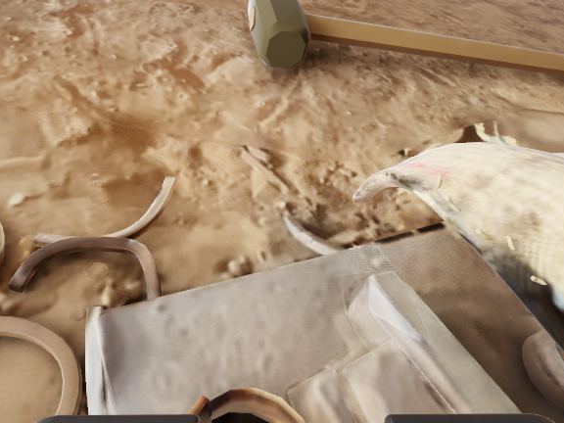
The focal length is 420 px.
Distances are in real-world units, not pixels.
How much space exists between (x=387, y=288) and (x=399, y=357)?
0.108ft

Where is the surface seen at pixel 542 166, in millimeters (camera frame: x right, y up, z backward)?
(122, 21, -203)

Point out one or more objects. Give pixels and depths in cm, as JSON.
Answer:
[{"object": "sledgehammer", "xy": [286, 44], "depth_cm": 44.5}, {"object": "oval brown metal ring", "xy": [220, 406], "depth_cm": 16.0}]

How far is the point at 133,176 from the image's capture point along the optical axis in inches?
14.44

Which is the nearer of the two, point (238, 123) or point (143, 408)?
point (143, 408)

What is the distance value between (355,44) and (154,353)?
44.8 centimetres

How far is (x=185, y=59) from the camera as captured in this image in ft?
1.557

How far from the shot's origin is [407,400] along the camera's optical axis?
0.184m

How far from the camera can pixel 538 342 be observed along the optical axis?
9.04 inches

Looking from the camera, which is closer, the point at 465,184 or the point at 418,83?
the point at 465,184

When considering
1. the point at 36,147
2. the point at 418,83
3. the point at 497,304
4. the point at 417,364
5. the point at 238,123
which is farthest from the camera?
the point at 418,83

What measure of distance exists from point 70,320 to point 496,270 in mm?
235

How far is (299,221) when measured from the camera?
370mm

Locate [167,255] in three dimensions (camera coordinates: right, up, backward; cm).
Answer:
(-8.5, -3.2, -31.2)

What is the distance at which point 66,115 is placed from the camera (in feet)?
1.283

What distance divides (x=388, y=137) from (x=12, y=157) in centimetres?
35.8

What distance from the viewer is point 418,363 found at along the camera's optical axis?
0.191 m

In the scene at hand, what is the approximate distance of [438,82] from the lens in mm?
545
